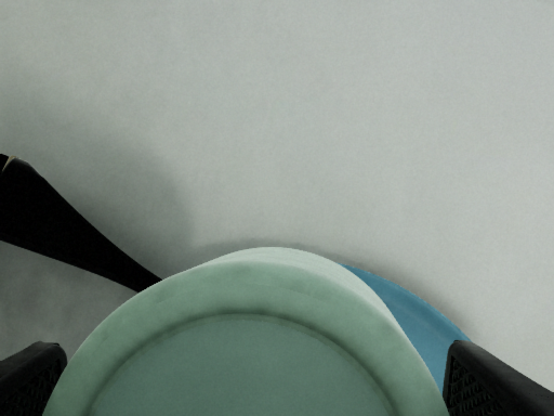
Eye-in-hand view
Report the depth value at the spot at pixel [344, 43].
~0.224 meters

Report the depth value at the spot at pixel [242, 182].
~0.213 meters

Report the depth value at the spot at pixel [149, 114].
~0.217 meters

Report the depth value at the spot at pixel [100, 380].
~0.067 meters

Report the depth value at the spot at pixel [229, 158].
~0.214 meters

